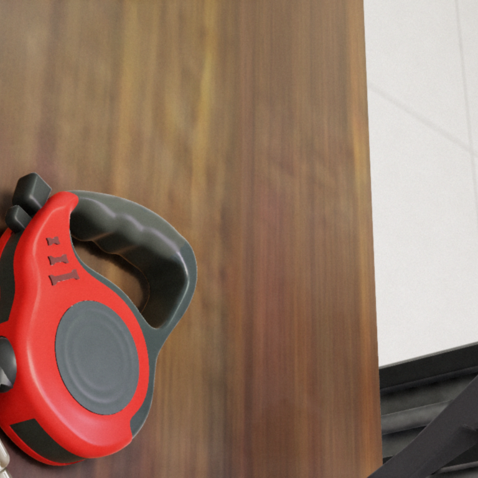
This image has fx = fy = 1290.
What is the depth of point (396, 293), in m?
2.203
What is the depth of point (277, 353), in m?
0.652
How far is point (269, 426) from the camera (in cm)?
63.1
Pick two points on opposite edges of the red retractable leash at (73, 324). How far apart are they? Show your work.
True size ≈ 11.6 cm
Opposite edges: (26, 453), (120, 197)
Apparent size = √((120 − 26)² + (453 − 197)²) = 273 px
